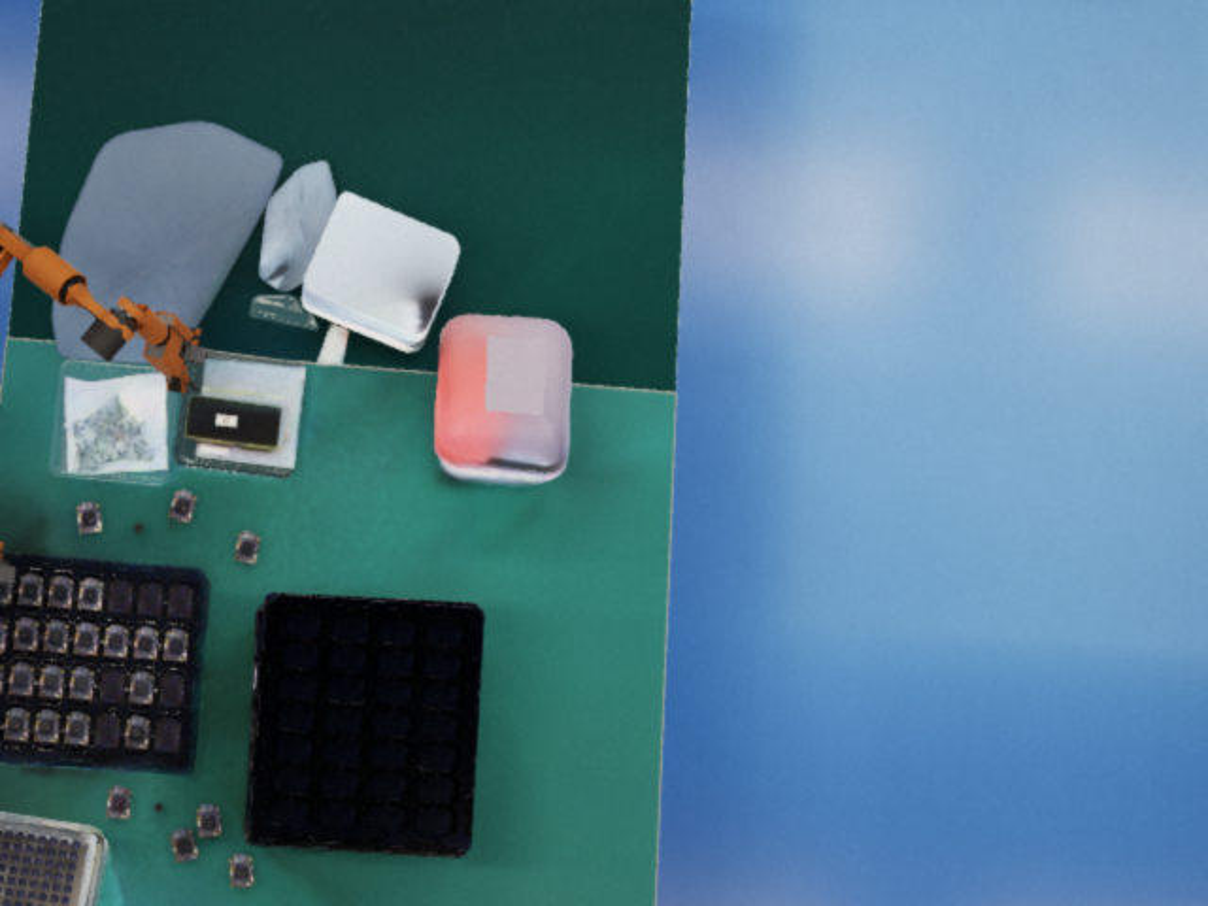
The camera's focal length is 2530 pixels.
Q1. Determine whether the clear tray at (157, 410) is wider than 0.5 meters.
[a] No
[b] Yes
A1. a

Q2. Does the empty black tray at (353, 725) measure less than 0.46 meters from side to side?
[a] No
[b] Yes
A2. b

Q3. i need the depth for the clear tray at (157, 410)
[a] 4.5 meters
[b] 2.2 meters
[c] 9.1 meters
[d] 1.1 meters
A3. a

